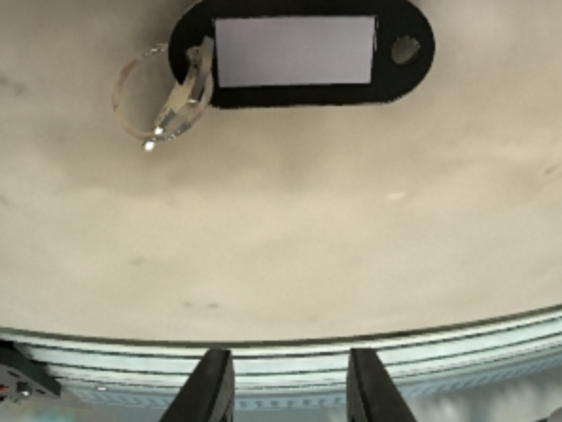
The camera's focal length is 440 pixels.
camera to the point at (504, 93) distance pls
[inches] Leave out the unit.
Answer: 3.6
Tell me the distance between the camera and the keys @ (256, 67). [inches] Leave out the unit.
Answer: 3.0
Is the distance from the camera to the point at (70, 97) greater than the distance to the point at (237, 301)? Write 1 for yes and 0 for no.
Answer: 0
